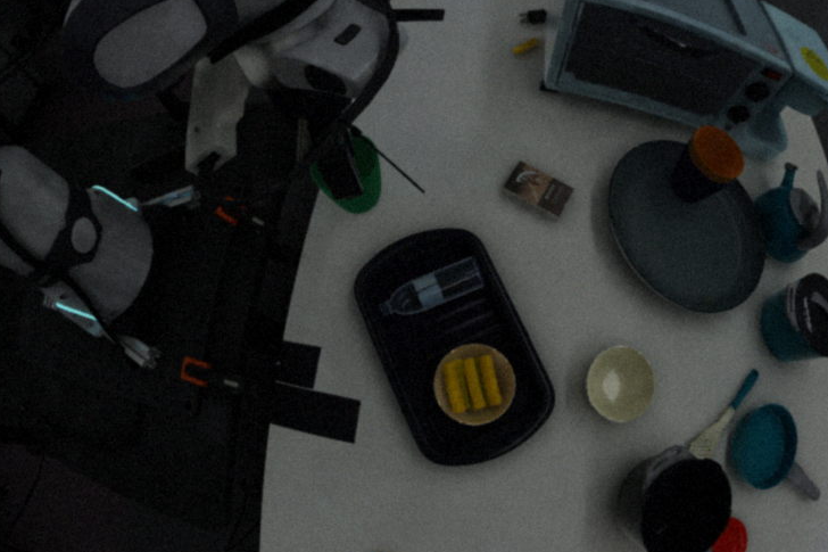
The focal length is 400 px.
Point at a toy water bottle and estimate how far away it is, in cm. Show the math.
Location: (403, 299)
Edges: (381, 310), (481, 270)
Size in pixels = sqrt((481 - 381)**2 + (310 - 270)**2) = 108 px
Real size ~ 11.6 cm
Distance from the camera = focal length * real size / size in pixels = 400 * 11.6 / 108 = 43.0 cm
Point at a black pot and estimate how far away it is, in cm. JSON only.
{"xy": [695, 494], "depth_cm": 39.2}
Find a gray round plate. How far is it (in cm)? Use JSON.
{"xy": [696, 245], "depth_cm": 48.2}
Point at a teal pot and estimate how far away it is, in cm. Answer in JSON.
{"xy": [786, 336], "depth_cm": 40.5}
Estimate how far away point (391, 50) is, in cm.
20.5
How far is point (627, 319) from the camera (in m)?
0.461
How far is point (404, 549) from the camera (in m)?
0.391
